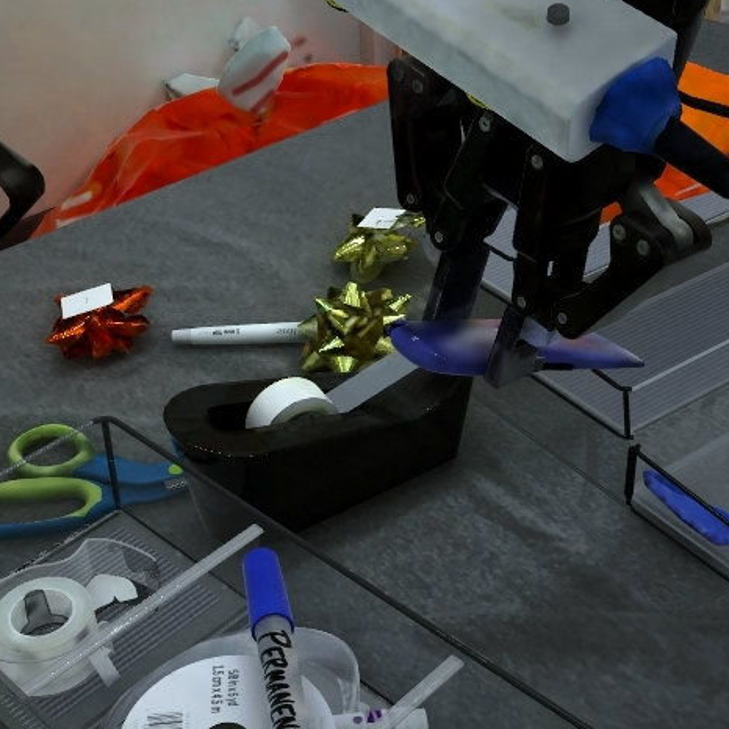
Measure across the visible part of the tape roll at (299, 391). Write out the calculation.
Real size ≈ 3.6 cm
Opposite edges: (252, 404), (328, 397)
Size in pixels = √((328 − 252)² + (404 − 397)²) = 76 px
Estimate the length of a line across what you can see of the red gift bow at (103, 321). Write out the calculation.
Real size ≈ 5.4 cm
Opposite edges: (56, 321), (149, 321)
Size in pixels = 149 − 56 = 93 px
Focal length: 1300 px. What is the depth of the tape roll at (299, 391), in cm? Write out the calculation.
Depth = focal length × real size ÷ size in pixels = 1300 × 3.6 ÷ 76 = 61.6 cm
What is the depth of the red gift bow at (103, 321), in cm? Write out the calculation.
Depth = focal length × real size ÷ size in pixels = 1300 × 5.4 ÷ 93 = 75.5 cm
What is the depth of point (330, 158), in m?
0.974
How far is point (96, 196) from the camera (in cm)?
205.8
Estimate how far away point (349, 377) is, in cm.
65.2
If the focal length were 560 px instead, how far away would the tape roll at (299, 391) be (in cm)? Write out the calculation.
Depth = focal length × real size ÷ size in pixels = 560 × 3.6 ÷ 76 = 26.5 cm
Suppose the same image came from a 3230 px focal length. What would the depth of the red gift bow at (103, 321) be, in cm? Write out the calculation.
Depth = focal length × real size ÷ size in pixels = 3230 × 5.4 ÷ 93 = 187.5 cm
